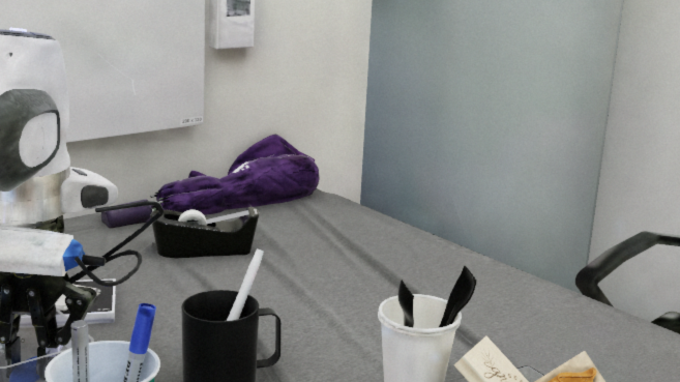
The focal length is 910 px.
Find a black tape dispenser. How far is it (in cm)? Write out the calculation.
Position in the image: (242, 232)
Endpoints: (154, 235), (255, 231)
Size in pixels = √((255 − 154)² + (235 − 231)²) = 101 px
True size ≈ 15.0 cm
Depth = focal length × true size ÷ size in pixels = 910 × 15.0 ÷ 101 = 135.1 cm
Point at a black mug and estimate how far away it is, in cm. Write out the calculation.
Position in the image: (224, 372)
Endpoints: (182, 347), (280, 347)
Size in pixels = 280 − 182 = 98 px
True size ≈ 11.1 cm
Depth = focal length × true size ÷ size in pixels = 910 × 11.1 ÷ 98 = 103.1 cm
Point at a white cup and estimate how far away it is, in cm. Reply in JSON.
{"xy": [407, 366], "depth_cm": 95.7}
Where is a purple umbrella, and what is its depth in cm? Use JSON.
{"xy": [257, 166], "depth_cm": 161.4}
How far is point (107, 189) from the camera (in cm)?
92.0
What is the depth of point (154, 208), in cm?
152.1
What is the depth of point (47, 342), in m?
0.926
